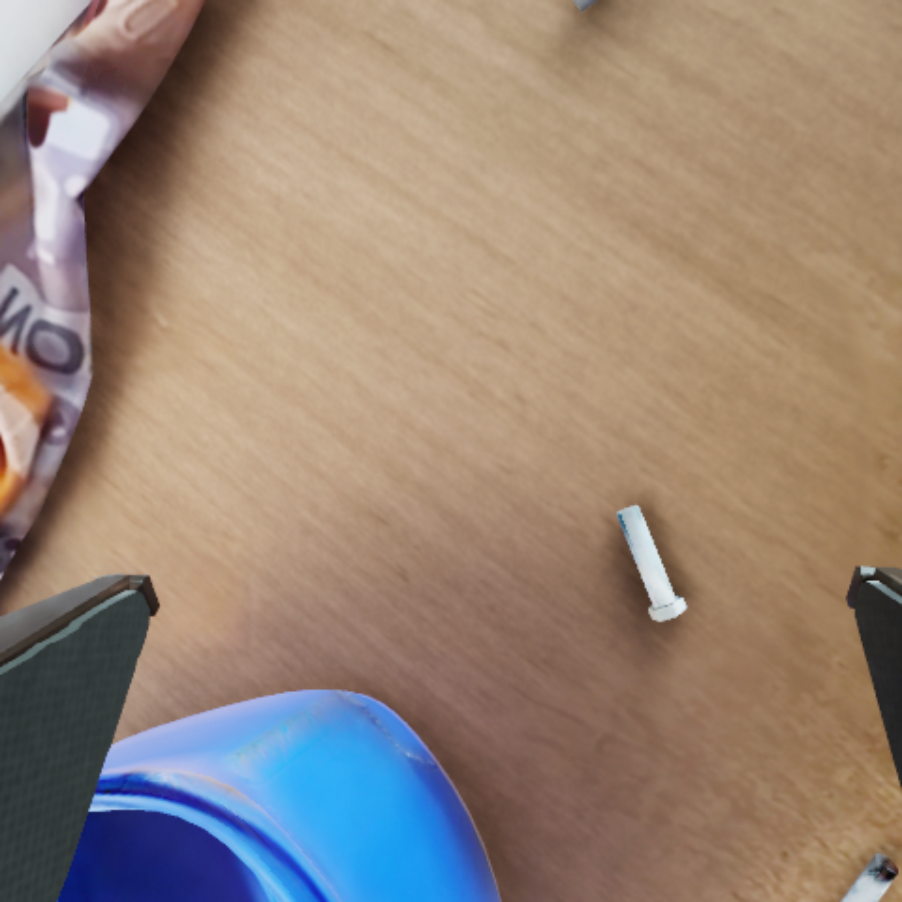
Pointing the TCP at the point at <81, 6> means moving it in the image up.
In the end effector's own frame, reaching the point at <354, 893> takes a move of forty-three millimetres to the left, one hundred twenty-seven millimetres down and thirty-one millimetres forward.
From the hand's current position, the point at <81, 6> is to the left.
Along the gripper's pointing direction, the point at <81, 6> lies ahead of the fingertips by two hundred sixteen millimetres.
